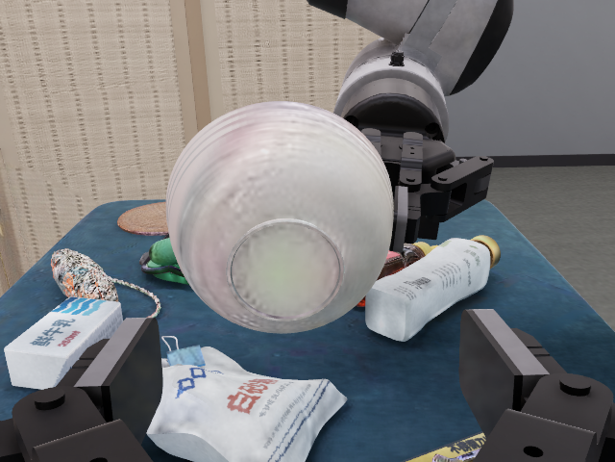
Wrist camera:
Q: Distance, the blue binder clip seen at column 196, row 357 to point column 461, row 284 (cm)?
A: Around 31.3 cm, point to point.
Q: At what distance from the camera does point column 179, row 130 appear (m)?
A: Close to 1.428 m.
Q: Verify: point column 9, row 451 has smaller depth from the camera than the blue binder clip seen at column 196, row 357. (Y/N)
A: Y
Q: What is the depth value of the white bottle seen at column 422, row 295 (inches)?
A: The depth is 24.2 in.
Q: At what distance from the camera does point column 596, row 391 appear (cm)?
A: About 10.3 cm from the camera.
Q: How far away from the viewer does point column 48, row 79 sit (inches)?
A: It's 51.7 in away.
